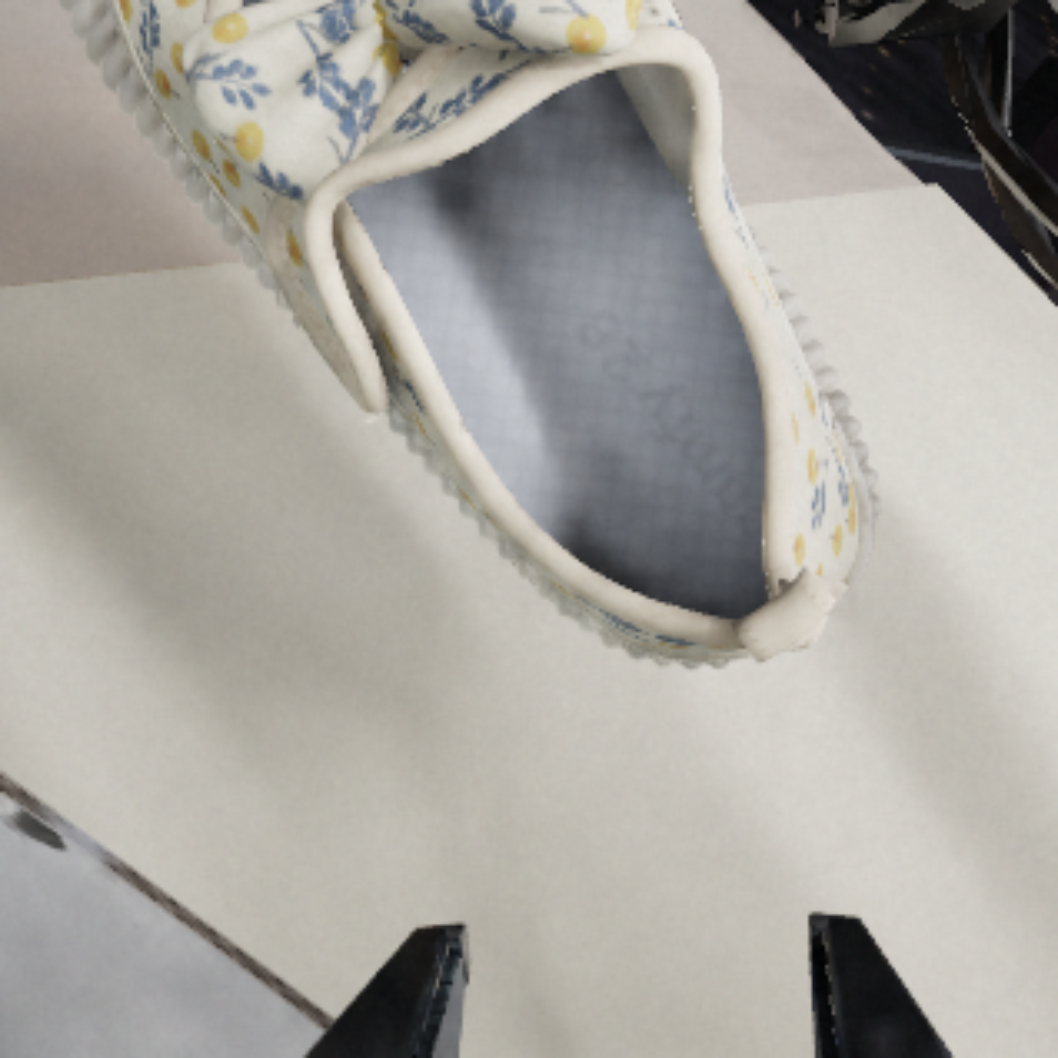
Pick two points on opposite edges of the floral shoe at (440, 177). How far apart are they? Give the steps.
True size ≈ 6.6 cm
Edges: (276, 295), (675, 10)
Size in the image = √((675 - 276)² + (295 - 10)²) = 490 px
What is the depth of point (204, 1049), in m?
0.166
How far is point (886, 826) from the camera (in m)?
0.386
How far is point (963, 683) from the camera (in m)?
0.456
